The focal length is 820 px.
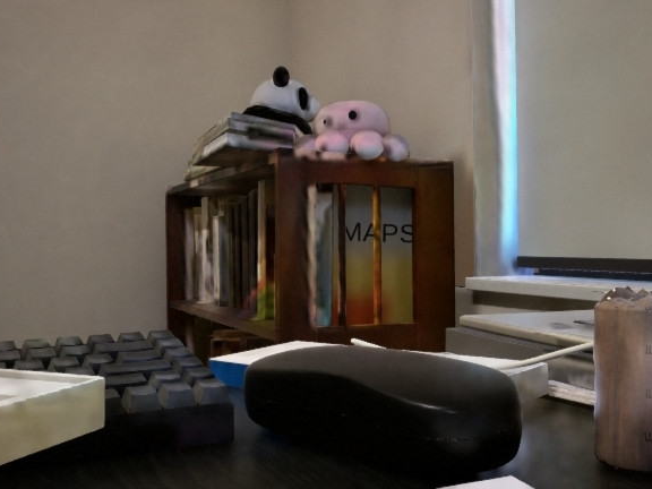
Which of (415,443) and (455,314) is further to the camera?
(455,314)

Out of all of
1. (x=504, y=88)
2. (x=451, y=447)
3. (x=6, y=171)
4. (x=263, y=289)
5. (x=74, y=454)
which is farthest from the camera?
(x=6, y=171)

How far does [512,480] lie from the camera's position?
13.47 inches

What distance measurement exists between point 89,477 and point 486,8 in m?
1.049

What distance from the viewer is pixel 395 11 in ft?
4.863

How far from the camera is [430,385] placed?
0.379 m

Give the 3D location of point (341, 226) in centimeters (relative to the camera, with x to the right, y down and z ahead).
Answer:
(2.3, -2.6, 123.1)

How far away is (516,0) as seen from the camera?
124.4cm

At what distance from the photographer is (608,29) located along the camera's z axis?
1058 mm

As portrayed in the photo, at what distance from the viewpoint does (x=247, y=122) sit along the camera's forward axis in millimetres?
1214

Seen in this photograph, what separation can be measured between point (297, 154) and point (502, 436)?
868mm

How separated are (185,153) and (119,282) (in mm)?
332

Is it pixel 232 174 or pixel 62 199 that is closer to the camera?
pixel 232 174

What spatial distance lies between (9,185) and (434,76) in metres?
0.968

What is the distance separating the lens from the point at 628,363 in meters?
0.368

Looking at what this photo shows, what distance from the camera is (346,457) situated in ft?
1.349

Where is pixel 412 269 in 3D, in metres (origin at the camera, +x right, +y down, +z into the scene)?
(0.136, 0.040, 1.292)
